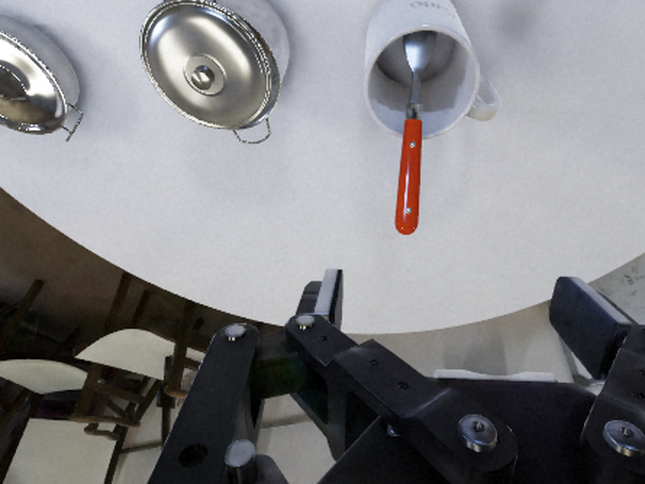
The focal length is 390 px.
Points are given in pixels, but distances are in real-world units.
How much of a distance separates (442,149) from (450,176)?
37 millimetres

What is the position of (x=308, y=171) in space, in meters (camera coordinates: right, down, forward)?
(-0.013, -0.080, 0.452)

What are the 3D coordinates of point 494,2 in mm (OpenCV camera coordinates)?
(143, -196, 309)

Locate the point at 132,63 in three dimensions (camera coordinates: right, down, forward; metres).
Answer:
(-0.173, -0.166, 0.389)

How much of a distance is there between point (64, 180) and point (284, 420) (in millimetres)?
1330

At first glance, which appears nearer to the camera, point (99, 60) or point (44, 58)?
point (44, 58)

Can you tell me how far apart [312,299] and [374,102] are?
0.21 m

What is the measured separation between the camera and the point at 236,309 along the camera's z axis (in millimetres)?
673

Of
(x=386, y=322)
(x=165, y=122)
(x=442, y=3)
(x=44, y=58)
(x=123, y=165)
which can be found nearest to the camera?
(x=442, y=3)

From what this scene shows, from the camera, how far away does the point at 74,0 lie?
35.7 centimetres

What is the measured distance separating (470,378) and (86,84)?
0.46 m

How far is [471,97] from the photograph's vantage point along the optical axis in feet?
0.89

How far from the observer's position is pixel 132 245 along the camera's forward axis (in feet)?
1.90

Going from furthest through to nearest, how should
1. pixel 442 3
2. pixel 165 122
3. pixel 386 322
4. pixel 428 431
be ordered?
pixel 386 322 > pixel 165 122 > pixel 442 3 > pixel 428 431

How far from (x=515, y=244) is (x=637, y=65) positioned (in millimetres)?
237

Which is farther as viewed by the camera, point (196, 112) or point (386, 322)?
point (386, 322)

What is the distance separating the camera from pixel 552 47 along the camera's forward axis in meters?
0.33

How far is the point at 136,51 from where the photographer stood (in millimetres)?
380

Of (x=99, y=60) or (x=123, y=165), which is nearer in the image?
(x=99, y=60)

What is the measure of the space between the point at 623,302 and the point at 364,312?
0.98 m

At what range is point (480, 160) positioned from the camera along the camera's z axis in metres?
0.41

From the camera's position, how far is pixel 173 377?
4.196ft

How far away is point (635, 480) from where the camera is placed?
0.179ft
